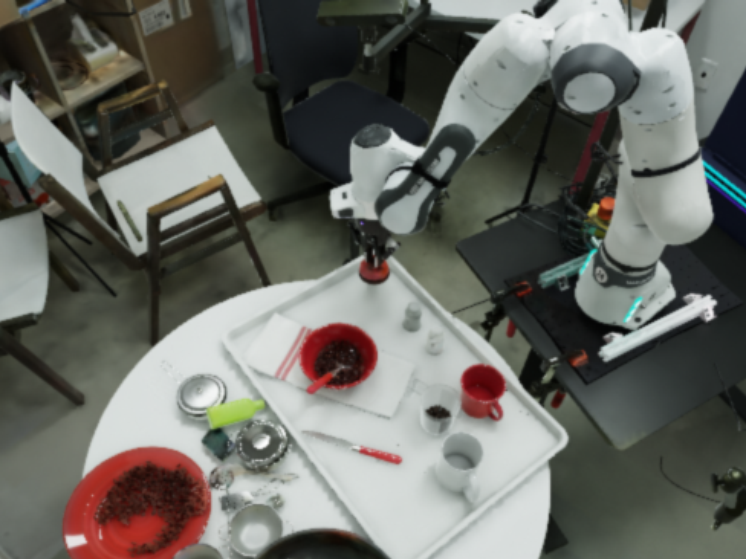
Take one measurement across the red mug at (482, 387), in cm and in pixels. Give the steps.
True size ≈ 11.0 cm
Opposite edges: (479, 418), (485, 365)
Size in the image = √((485 − 479)² + (418 − 365)²) = 53 px
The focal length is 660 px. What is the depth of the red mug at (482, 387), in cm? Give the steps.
Depth = focal length × true size / size in the image = 660 × 11.0 / 53 = 137.0 cm
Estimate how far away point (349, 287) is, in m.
1.565
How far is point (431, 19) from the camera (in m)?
1.435
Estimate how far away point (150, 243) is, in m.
1.942
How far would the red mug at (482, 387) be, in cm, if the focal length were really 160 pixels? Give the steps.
Depth = focal length × true size / size in the image = 160 × 11.0 / 53 = 33.2 cm
